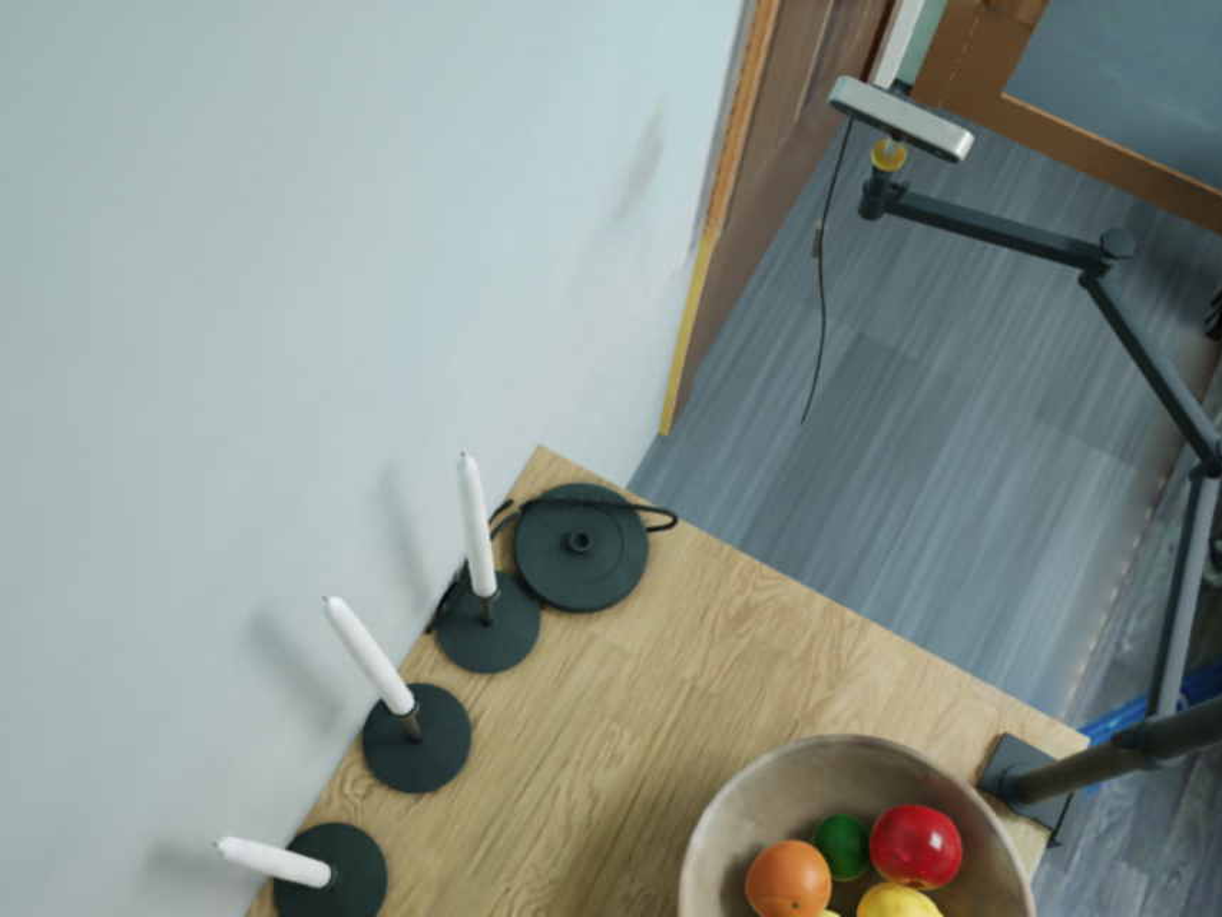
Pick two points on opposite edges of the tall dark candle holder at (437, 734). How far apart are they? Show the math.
Physical size ≈ 10.9 cm
Opposite edges: (417, 683), (417, 793)
Size in pixels = 793 - 683 = 110 px
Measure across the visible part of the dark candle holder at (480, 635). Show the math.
Physical size ≈ 11.0 cm
Opposite edges: (464, 668), (521, 580)
Size in pixels = √((521 - 464)² + (668 - 580)²) = 105 px
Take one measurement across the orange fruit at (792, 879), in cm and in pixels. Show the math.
Physical size ≈ 7.7 cm
Opposite edges: (746, 879), (830, 879)
Size in pixels = 830 - 746 = 84 px
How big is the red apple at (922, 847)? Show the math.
Physical size ≈ 8.1 cm
Opposite edges: (869, 847), (960, 847)
Size in pixels = 960 - 869 = 91 px
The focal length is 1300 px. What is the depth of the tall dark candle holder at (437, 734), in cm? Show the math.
Depth = focal length × physical size / size in pixels = 1300 × 10.9 / 110 = 128.8 cm
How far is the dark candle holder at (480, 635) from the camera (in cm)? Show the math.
Depth = focal length × physical size / size in pixels = 1300 × 11.0 / 105 = 136.2 cm
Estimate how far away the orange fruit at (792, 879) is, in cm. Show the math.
Depth = focal length × physical size / size in pixels = 1300 × 7.7 / 84 = 119.2 cm
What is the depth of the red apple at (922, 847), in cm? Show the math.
Depth = focal length × physical size / size in pixels = 1300 × 8.1 / 91 = 115.7 cm
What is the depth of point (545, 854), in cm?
128.2
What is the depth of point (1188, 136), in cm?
235.9
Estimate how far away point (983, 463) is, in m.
2.331
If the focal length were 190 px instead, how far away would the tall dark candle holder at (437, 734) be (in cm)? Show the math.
Depth = focal length × physical size / size in pixels = 190 × 10.9 / 110 = 18.8 cm
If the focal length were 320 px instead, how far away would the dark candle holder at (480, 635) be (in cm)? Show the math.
Depth = focal length × physical size / size in pixels = 320 × 11.0 / 105 = 33.5 cm
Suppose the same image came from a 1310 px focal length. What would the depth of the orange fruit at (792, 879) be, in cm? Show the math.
Depth = focal length × physical size / size in pixels = 1310 × 7.7 / 84 = 120.1 cm
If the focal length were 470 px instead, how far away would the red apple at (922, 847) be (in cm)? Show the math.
Depth = focal length × physical size / size in pixels = 470 × 8.1 / 91 = 41.8 cm
